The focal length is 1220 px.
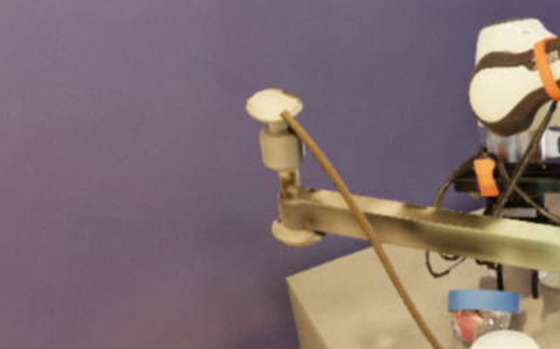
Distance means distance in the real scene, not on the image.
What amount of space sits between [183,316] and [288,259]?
0.572ft

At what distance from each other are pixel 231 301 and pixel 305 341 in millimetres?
127

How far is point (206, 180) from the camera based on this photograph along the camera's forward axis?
5.534 feet

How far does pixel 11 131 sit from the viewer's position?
155.2 centimetres

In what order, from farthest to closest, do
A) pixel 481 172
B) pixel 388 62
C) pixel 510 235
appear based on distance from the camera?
pixel 388 62 → pixel 481 172 → pixel 510 235

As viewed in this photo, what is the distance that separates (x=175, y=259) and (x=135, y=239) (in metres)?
0.071

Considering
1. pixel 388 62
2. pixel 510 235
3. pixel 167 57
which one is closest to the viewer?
pixel 510 235

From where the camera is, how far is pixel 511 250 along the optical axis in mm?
893

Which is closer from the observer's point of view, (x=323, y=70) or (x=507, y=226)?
(x=507, y=226)

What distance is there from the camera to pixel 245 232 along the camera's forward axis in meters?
1.748

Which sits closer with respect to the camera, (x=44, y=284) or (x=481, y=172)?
(x=481, y=172)

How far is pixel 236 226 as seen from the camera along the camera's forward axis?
1739mm

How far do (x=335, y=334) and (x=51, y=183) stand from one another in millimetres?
437

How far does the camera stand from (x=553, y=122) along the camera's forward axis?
4.720ft

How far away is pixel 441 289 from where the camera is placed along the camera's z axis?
1.724 meters

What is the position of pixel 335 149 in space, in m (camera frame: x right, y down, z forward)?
(0.079, -0.036, 1.738)

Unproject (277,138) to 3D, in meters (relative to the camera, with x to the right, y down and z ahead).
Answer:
(-0.002, -0.028, 0.951)

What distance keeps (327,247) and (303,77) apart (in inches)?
11.17

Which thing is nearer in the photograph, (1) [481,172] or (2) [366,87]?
(1) [481,172]

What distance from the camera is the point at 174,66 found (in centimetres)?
159.1

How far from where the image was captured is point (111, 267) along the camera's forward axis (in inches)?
66.79

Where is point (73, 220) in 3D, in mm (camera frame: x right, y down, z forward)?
(-278, 61, 1641)

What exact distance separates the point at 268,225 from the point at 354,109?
20.8cm
